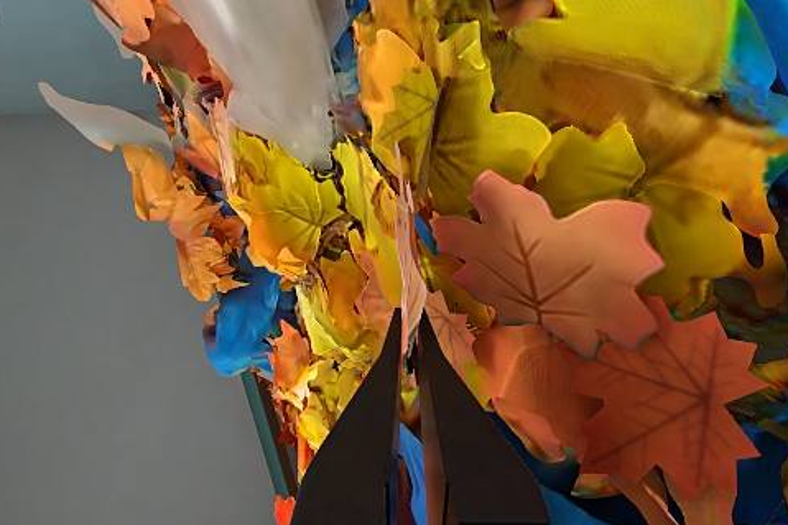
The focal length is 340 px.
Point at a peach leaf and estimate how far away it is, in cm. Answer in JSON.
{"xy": [604, 265], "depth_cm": 12.1}
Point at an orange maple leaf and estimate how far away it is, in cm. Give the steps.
Location: (701, 369)
Endpoints: (635, 483), (679, 322)
Size in the image = sqrt((679 - 635)**2 + (483 - 322)**2) = 167 px
Real size ~ 5.5 cm
Distance = focal length * real size / size in the image = 340 * 5.5 / 167 = 11.2 cm
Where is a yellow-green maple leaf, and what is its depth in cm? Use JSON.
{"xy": [420, 122], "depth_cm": 15.1}
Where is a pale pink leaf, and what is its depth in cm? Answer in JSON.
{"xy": [417, 290], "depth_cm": 12.0}
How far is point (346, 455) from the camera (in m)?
0.09
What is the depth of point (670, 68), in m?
0.12
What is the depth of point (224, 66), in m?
0.19
